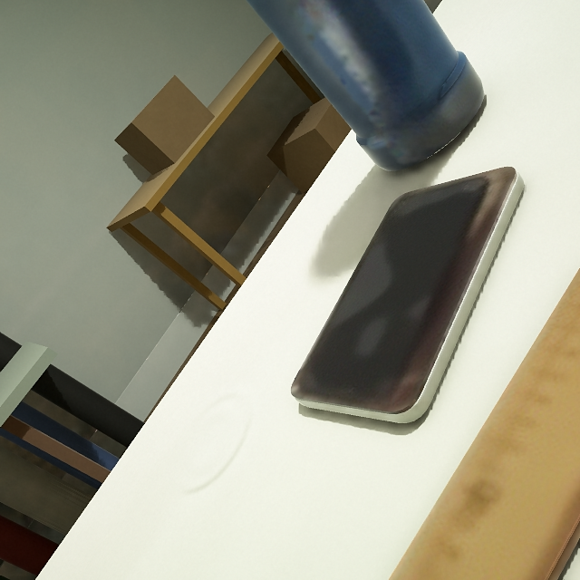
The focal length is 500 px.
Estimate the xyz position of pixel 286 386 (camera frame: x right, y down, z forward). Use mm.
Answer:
(-2, 58, 303)

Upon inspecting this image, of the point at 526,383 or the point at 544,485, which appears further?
the point at 526,383

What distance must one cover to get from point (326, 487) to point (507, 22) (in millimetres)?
405

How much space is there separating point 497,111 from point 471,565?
286mm

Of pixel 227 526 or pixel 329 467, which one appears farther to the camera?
pixel 227 526

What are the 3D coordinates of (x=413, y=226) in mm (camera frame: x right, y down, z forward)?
(73, -38, 298)

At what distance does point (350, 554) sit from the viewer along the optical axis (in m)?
0.20

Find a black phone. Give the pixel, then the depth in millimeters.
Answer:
(418, 310), 246 millimeters

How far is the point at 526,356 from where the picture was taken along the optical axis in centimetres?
19.1

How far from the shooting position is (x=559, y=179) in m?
0.25

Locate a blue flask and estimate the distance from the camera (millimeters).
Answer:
[403,81], 328 millimeters

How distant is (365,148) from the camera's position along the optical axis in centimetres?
37.9

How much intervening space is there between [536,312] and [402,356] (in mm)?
60

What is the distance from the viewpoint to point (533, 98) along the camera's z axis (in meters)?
0.32

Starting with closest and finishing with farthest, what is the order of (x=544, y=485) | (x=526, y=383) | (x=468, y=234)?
(x=544, y=485), (x=526, y=383), (x=468, y=234)

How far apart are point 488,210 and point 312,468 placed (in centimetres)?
15.7

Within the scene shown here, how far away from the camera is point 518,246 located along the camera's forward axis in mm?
241

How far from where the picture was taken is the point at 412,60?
32.3 cm

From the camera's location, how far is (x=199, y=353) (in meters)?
0.43
